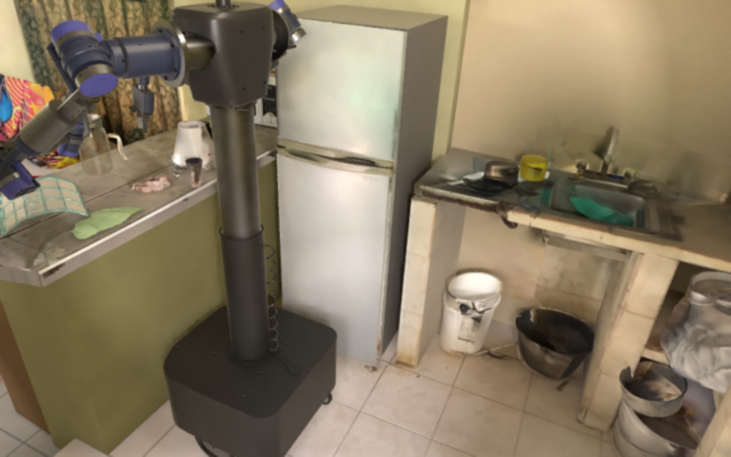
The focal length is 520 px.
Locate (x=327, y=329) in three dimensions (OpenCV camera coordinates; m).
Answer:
(-0.168, 0.453, 2.310)

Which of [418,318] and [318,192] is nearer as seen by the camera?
[318,192]

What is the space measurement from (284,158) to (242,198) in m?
0.575

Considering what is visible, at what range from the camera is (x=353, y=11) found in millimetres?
2301

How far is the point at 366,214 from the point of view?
2.261 meters

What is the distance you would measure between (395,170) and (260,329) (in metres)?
0.855

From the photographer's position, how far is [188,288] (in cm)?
236.1

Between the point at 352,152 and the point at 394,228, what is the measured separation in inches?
16.31

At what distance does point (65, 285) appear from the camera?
176.5cm

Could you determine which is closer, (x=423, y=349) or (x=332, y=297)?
(x=332, y=297)

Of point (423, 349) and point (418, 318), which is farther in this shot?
point (423, 349)

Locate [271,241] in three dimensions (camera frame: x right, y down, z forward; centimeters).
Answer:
(-52.8, 7.2, 291.2)

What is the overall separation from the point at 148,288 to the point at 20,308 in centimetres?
44.8

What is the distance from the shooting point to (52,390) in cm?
212.6

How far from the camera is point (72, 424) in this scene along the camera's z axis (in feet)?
7.155

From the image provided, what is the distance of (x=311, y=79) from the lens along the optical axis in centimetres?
208.5

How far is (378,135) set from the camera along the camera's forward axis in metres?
2.088
